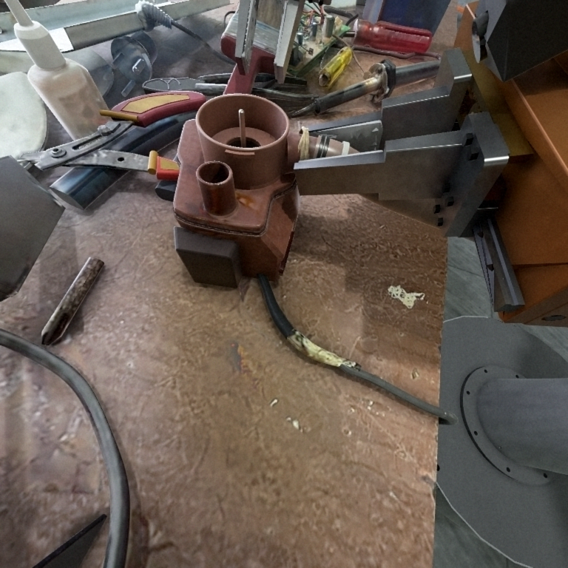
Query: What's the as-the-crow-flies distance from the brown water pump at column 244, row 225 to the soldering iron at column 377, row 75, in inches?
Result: 10.4
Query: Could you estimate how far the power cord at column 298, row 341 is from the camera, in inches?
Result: 5.0
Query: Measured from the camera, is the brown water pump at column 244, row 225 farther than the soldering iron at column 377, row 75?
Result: nope
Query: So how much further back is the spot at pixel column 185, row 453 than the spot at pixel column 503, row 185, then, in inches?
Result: 1.1
